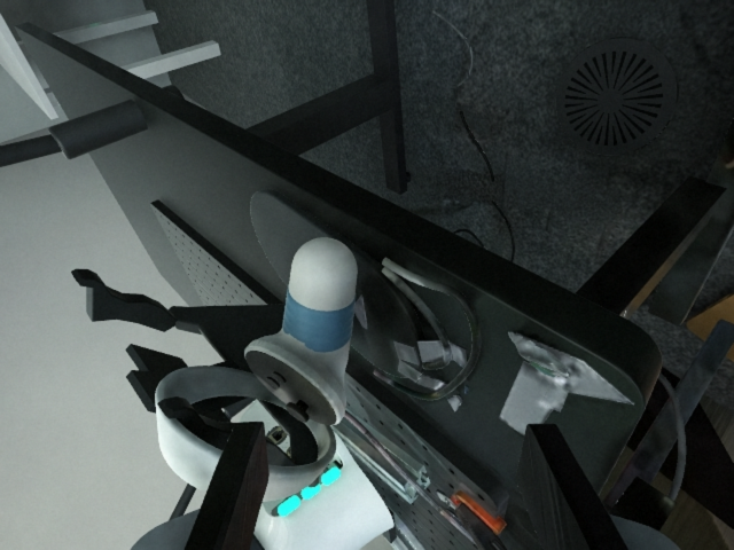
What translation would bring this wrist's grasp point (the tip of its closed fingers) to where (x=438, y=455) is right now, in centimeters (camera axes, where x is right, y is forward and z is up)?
(4.5, 19.5, -8.8)

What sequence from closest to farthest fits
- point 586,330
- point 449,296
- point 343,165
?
1. point 586,330
2. point 449,296
3. point 343,165

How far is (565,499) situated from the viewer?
8.9 centimetres

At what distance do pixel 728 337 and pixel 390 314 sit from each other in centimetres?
33.7

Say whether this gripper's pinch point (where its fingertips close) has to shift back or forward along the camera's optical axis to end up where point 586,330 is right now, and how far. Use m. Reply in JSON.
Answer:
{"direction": "forward", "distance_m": 0.055}

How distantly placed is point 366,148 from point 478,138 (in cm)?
49.3

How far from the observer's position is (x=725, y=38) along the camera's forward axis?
682 mm

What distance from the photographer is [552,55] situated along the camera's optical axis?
0.89 metres

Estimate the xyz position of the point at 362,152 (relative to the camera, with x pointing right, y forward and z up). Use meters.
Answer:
(-0.014, 1.547, 0.433)

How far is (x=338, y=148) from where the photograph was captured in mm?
1644

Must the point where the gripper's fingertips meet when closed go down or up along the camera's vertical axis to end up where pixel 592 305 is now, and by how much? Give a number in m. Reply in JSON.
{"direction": "up", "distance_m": 0.029}

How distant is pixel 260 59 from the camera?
1.73 meters

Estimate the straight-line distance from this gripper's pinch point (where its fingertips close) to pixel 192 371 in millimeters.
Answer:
165

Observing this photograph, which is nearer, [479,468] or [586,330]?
[586,330]

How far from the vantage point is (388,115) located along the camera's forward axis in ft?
4.04

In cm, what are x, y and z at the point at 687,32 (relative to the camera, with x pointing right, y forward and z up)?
(52.3, 71.2, 39.5)

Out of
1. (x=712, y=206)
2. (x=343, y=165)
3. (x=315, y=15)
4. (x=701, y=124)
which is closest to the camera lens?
(x=712, y=206)

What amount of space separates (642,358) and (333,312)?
0.13 m

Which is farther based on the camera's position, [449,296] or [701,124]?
[701,124]

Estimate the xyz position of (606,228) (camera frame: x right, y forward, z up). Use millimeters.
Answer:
(545, 996, 106)

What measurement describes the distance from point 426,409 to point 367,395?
62 mm

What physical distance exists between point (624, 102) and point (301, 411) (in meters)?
0.89

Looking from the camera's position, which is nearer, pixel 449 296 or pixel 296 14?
pixel 449 296

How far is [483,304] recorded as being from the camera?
0.20 metres

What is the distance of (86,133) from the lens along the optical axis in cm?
43.9

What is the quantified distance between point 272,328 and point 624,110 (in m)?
0.84

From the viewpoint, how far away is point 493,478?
29.4 centimetres
